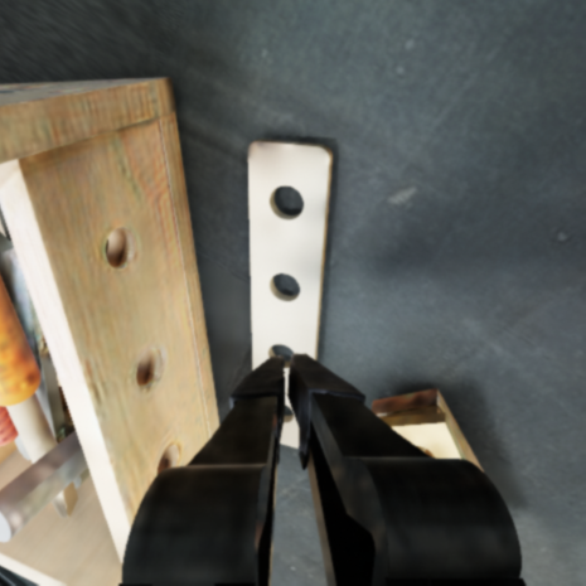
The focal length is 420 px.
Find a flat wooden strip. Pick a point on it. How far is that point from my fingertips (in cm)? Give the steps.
Where the fingertips would meet: at (286, 375), depth ≈ 13.8 cm
Flat wooden strip: at (298, 315), depth ≈ 17.6 cm
Ahead = object depth - fingertip depth = 17.6 - 13.8 = 3.8 cm
Right of the fingertips ≈ 0.7 cm
Down from the fingertips ≈ -1.5 cm
Distance = √(ahead² + right² + down²) = √(3.8² + 0.7² + (-1.5)²) = 4.1 cm
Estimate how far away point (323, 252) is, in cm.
16.0
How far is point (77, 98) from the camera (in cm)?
11.5
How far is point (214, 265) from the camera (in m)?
0.188
